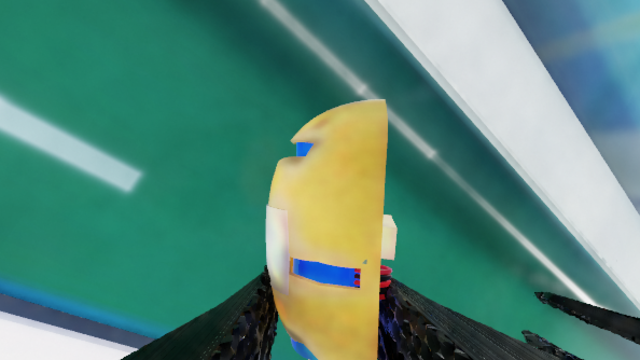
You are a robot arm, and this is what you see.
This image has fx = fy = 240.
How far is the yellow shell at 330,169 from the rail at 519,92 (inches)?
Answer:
about 10.6 in
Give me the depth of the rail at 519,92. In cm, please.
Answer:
about 23.6 cm
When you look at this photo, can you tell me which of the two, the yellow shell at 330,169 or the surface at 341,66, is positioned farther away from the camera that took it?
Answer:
the surface at 341,66
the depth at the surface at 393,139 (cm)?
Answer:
about 20.3 cm
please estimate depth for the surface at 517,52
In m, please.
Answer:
about 0.229 m
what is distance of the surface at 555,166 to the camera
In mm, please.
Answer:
about 271 mm
